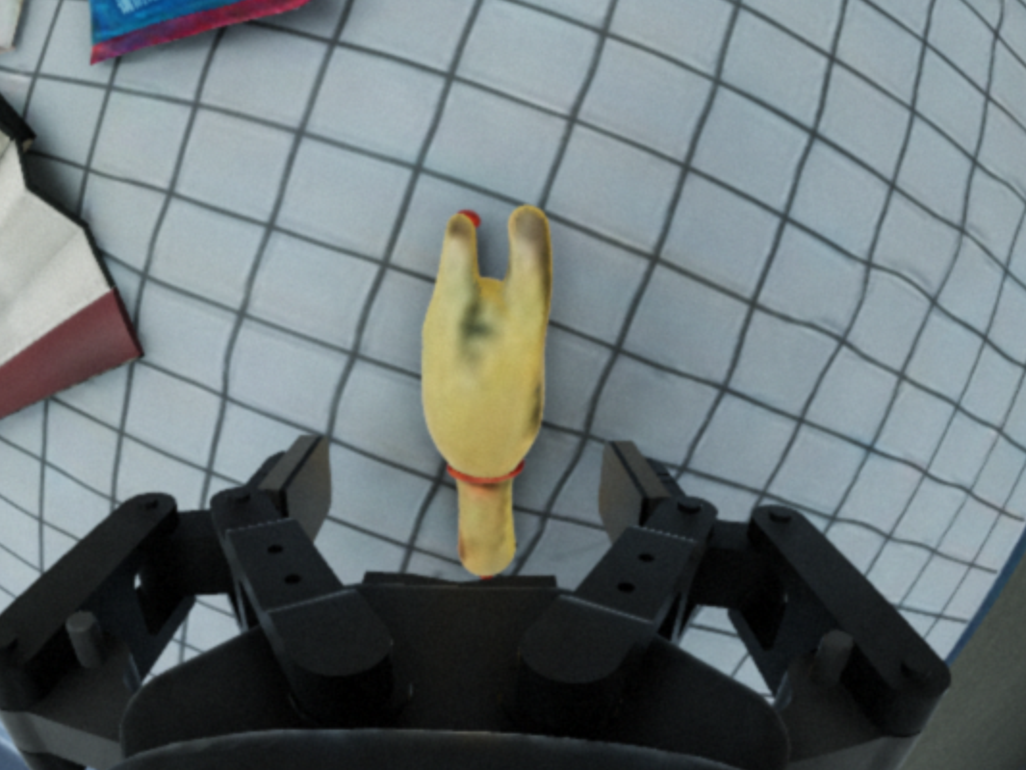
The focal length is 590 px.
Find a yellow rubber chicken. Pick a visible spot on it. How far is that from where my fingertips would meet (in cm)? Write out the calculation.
Where the fingertips would meet: at (465, 470), depth: about 15.6 cm
Yellow rubber chicken: at (464, 424), depth: about 18.8 cm
Ahead = object depth - fingertip depth = 18.8 - 15.6 = 3.2 cm
Right of the fingertips: about 0.1 cm
Down from the fingertips: about -0.9 cm
Straight-line distance = sqrt(ahead^2 + right^2 + down^2) = sqrt(3.2^2 + 0.1^2 + (-0.9)^2) = 3.3 cm
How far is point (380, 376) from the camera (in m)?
0.221
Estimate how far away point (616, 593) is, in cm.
7.3
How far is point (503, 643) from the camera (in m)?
0.072
